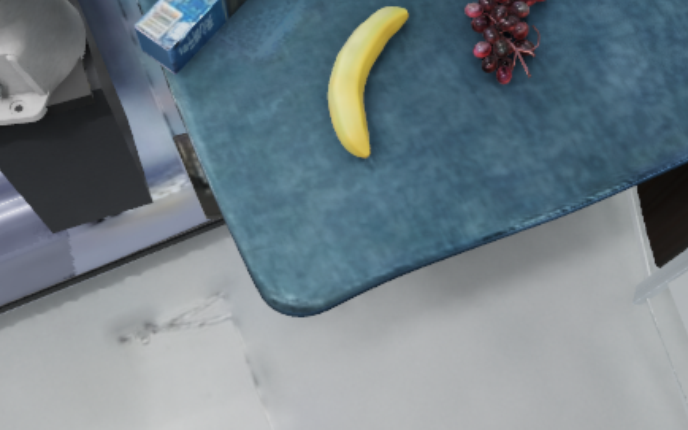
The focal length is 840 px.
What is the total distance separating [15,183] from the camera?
101.0 cm

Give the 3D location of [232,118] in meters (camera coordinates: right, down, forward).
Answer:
(-0.116, -0.101, 0.878)

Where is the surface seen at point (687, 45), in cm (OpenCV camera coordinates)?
(39.5, -19.5, 93.8)

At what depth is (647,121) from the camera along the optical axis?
90.3cm

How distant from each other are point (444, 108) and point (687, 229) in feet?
2.224

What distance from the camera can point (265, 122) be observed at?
2.884 ft

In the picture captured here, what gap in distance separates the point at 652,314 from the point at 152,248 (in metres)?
0.910

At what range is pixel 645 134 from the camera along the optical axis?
898 millimetres

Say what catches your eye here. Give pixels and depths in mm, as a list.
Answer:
- dark red grapes (509, 13): 923 mm
- yellow banana (355, 142): 847 mm

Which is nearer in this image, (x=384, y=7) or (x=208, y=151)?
(x=208, y=151)

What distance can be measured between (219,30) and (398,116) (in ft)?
0.712

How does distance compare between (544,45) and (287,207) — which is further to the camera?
(544,45)

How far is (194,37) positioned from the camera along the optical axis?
87.2 centimetres

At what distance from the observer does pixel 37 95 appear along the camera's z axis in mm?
854

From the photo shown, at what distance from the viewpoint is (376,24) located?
2.917 feet

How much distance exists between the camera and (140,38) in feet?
2.853

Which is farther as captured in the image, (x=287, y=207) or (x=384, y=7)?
(x=384, y=7)

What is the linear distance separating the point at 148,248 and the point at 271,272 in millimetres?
633
